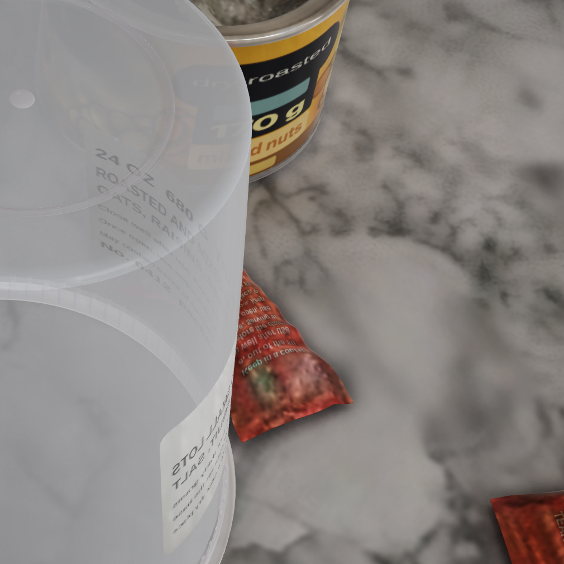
> What distance separates the spot at column 450, row 246 from the spot at column 544, row 5?
A. 61 mm
B. 106 mm
C. 35 mm
B.
> Assess if the spot at column 544, row 5 is at a larger distance from the camera than the spot at column 436, row 396.
A. Yes
B. No
A.
> Depth of the spot at column 352, row 390 from the viewer?
A. 477 mm
B. 917 mm
A.
> Estimate how far from the lens the spot at column 258, row 273 is.
A. 825 mm
B. 178 mm
C. 495 mm
D. 297 mm
C.
> The spot at column 388, row 434 — depth?
A. 470 mm
B. 740 mm
A.
